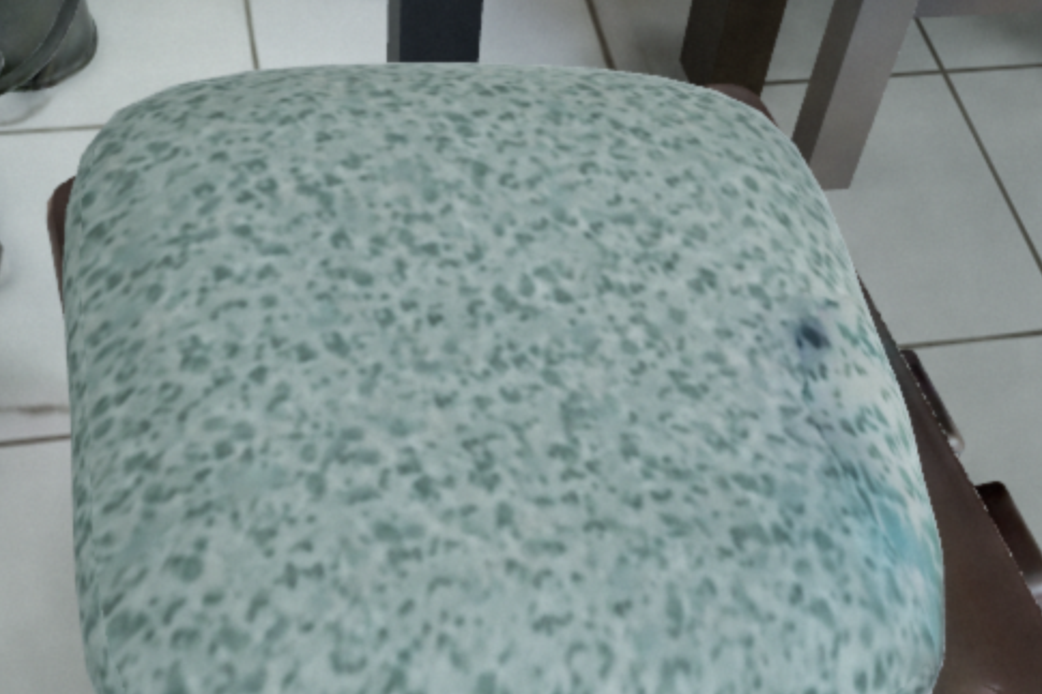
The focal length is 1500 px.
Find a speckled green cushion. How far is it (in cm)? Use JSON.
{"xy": [344, 559], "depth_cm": 44.0}
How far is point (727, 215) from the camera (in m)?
0.537
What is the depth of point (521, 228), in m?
0.518
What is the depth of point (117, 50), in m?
1.262
